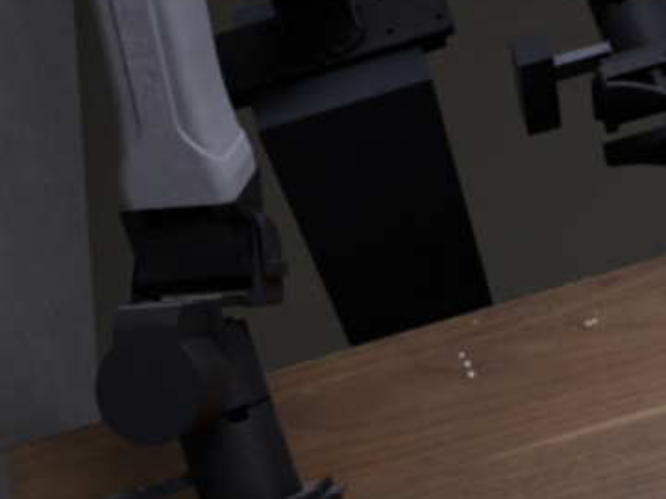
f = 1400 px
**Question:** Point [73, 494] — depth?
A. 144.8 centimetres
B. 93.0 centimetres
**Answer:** B

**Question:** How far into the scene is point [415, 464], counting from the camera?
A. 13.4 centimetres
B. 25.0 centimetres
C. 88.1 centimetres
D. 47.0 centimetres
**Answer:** C

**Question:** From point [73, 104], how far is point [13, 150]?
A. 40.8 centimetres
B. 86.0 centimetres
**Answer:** A

